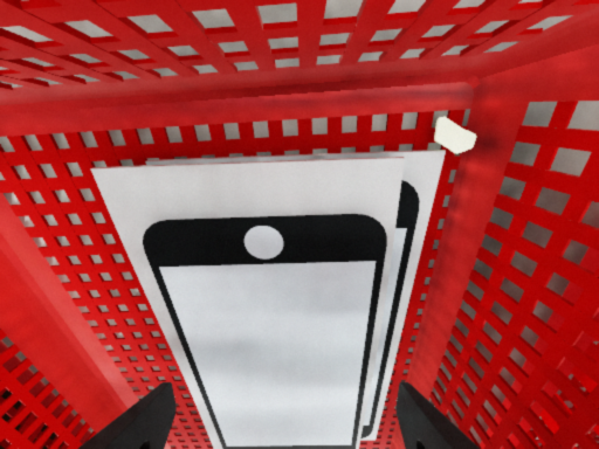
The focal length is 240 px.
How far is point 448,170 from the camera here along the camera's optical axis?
0.071m

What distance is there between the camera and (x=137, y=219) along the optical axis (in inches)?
2.67

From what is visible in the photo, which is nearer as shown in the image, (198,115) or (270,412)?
(198,115)

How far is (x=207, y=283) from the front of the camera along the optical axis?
76 mm

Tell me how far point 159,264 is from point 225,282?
20 mm

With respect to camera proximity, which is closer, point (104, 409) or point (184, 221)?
point (184, 221)

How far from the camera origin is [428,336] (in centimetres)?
9.7

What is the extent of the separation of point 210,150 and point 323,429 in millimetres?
138

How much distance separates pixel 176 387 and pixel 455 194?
6.03 inches

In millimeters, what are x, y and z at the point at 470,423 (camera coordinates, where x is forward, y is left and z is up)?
(79, -57, -67)

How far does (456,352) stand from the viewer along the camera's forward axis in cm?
8.2

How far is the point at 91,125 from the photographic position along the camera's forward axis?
0.066 meters

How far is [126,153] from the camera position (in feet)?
0.226

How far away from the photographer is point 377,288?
76mm

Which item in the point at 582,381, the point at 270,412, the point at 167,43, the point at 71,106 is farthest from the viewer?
the point at 270,412

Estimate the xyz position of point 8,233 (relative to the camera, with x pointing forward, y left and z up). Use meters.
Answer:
(0.081, 0.100, -0.003)

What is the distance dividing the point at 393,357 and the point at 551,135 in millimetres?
94
